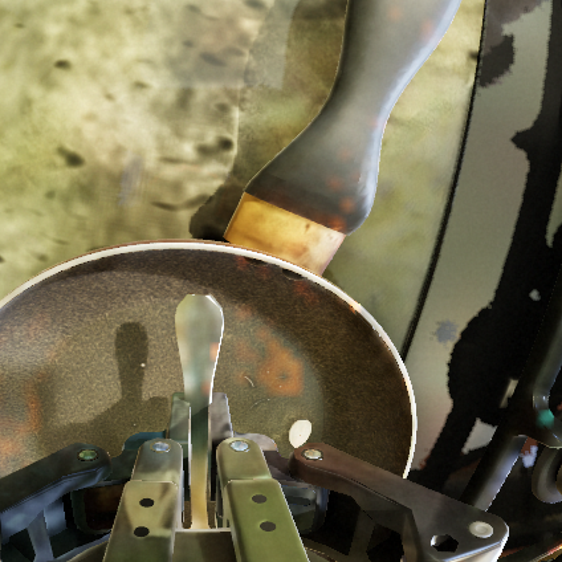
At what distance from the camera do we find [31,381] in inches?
7.24

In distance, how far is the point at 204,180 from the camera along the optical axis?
0.586ft

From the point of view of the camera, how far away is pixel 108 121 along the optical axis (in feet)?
0.537

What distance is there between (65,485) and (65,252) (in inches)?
4.21

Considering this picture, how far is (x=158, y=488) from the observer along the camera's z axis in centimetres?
9.1

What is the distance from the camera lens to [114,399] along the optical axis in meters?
0.195

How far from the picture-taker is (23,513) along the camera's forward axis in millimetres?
85

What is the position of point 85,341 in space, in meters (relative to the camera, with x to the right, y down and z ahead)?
(-0.080, 0.026, 0.184)

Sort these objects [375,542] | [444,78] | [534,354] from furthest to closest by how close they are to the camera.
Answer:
[534,354] > [444,78] > [375,542]

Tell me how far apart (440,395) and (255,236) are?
0.138m

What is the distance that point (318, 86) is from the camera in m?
0.175

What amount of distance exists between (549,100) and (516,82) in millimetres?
22

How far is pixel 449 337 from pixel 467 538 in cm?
14.7

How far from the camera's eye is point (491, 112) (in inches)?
7.47

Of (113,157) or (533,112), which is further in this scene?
(533,112)

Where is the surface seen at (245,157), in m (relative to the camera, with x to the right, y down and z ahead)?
(-0.013, -0.048, 0.179)

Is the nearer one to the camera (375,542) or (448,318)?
(375,542)
